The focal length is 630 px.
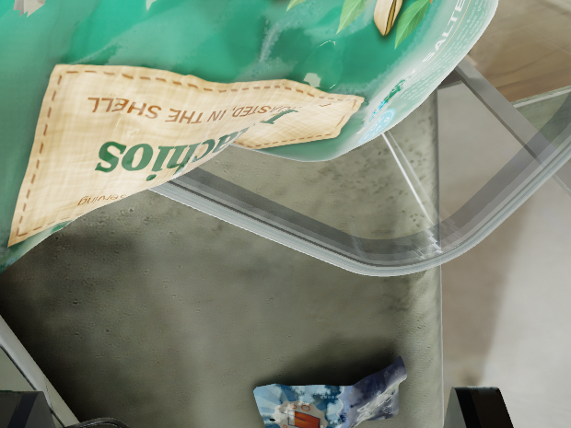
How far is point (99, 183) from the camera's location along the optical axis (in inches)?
6.54

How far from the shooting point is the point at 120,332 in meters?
0.36

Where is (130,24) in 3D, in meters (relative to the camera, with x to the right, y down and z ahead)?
(-0.033, -0.040, 0.133)

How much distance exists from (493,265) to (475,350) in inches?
5.73

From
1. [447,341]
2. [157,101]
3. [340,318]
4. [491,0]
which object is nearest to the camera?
[157,101]

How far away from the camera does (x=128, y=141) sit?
16.1 cm

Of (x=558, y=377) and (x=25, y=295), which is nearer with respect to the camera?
(x=25, y=295)

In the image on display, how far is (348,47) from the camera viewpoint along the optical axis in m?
0.18

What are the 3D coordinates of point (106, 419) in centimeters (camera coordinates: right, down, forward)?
(-8.9, 10.2, 31.5)

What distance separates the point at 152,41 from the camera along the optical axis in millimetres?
141

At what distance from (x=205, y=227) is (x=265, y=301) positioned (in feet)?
0.23

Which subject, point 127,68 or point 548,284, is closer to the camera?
point 127,68

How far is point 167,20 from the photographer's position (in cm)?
13.7

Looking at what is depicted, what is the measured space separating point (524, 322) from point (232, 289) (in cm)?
55.9

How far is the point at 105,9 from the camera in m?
0.13

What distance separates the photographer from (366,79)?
196 millimetres

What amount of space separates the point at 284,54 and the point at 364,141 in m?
0.10
